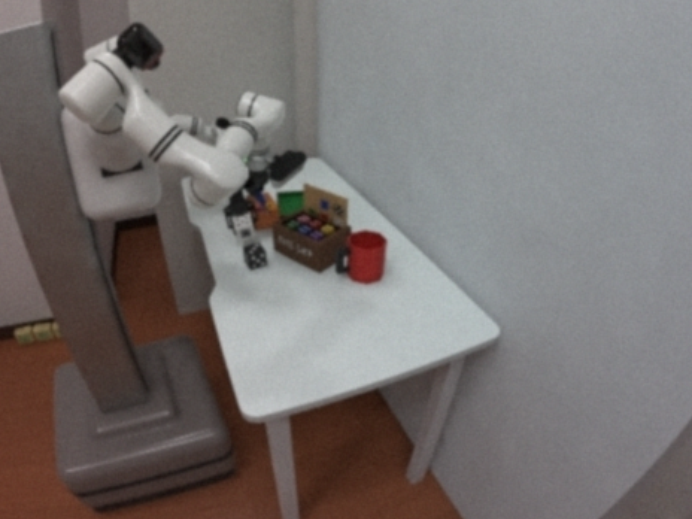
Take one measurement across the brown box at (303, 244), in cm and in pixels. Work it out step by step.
Physical size: about 14.0 cm
Edges: (295, 262), (318, 216)
Size in pixels = sqrt((318 - 295)^2 + (262 - 216)^2) = 51 px
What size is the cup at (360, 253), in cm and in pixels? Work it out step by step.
Physical size: about 13.5 cm
Edges: (358, 283), (363, 229)
Size in pixels = sqrt((363 - 358)^2 + (283 - 229)^2) = 54 px
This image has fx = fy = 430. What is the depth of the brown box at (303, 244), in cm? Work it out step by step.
Distance from the camera = focal length * physical size / size in pixels = 430 * 14.0 / 51 = 118.0 cm
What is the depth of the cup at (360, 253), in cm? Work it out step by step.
Distance from the camera = focal length * physical size / size in pixels = 430 * 13.5 / 54 = 107.5 cm
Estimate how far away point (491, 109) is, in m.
0.81
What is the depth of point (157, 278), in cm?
231.1
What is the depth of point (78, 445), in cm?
103.7
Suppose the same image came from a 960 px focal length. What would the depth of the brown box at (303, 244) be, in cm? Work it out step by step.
Distance from the camera = focal length * physical size / size in pixels = 960 * 14.0 / 51 = 263.5 cm
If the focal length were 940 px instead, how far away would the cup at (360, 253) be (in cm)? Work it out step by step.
Distance from the camera = focal length * physical size / size in pixels = 940 * 13.5 / 54 = 235.0 cm
